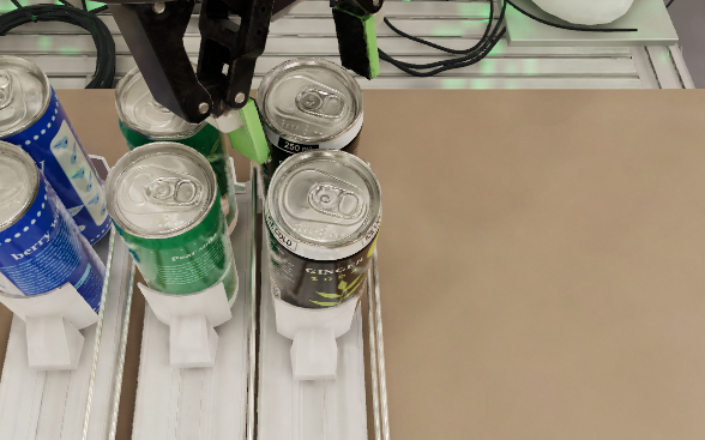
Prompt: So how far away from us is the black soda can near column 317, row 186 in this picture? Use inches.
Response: About 11.4 inches

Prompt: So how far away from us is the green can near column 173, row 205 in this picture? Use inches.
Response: About 11.2 inches

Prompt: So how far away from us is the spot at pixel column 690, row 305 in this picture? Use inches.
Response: About 17.3 inches

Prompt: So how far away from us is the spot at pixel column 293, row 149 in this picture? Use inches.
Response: About 12.1 inches

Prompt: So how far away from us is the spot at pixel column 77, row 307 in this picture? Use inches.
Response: About 14.1 inches

